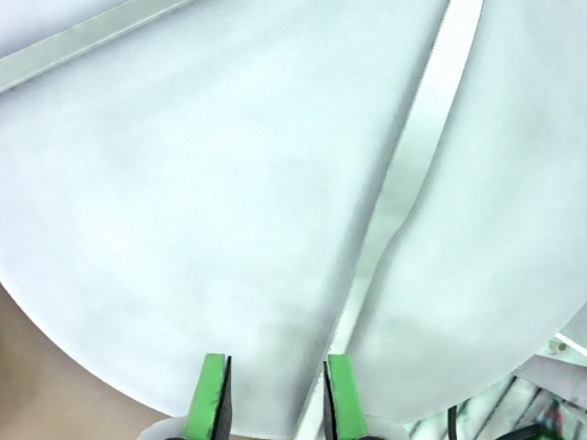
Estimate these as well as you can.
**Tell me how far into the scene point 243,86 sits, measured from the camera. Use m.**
0.17 meters

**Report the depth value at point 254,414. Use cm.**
18 centimeters

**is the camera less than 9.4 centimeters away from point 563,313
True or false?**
false

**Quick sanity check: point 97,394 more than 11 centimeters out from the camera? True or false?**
true

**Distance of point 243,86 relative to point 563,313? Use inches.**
6 inches

